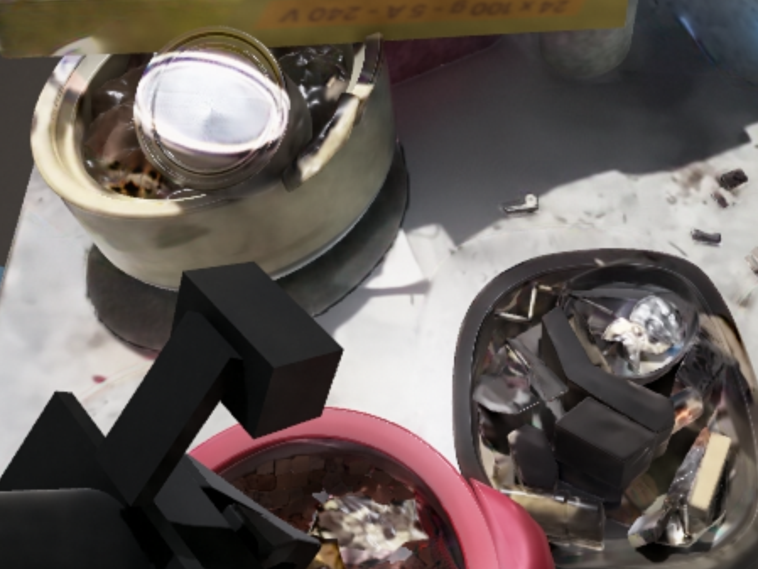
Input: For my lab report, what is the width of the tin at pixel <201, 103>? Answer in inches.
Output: A grasp on the tin at pixel <201, 103> requires a jaw opening of about 3.6 inches.
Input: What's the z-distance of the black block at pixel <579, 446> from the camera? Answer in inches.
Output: The black block at pixel <579, 446> has a depth from the camera of 15.1 inches.
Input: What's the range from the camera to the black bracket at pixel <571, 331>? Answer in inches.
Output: The black bracket at pixel <571, 331> lies at roughly 16.2 inches from the camera.
